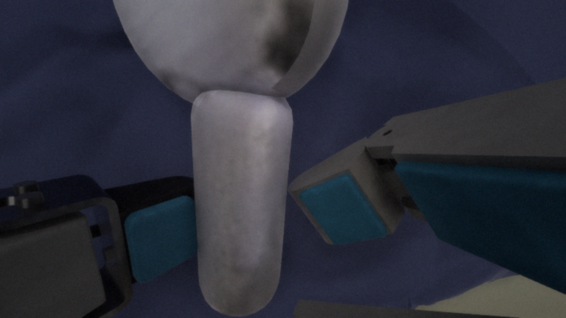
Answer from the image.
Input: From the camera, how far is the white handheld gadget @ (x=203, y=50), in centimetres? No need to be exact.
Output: Roughly 6 centimetres
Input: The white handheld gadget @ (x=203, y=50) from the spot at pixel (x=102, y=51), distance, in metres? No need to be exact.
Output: Roughly 0.06 metres
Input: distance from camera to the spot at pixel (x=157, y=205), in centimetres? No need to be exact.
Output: Roughly 6 centimetres
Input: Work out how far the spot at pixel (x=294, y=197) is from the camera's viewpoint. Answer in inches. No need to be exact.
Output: Roughly 3 inches
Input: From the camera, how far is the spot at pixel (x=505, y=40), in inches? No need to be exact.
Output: Roughly 3 inches
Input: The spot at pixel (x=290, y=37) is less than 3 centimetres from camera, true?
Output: No
